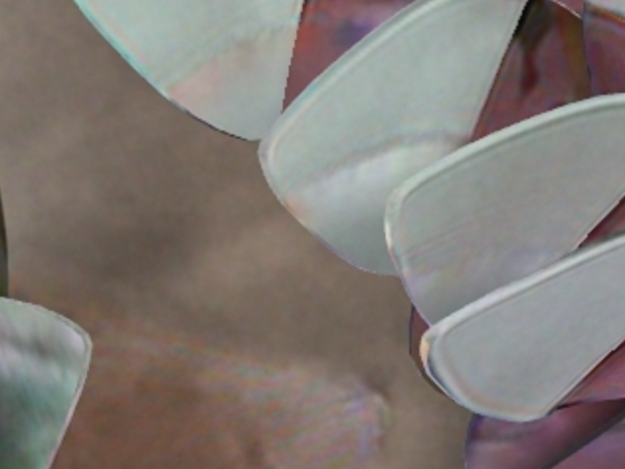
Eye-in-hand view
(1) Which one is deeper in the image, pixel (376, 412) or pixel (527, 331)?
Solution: pixel (376, 412)
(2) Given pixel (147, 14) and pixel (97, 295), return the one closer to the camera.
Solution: pixel (147, 14)
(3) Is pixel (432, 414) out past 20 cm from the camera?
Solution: Yes
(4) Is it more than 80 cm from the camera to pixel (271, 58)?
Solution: No
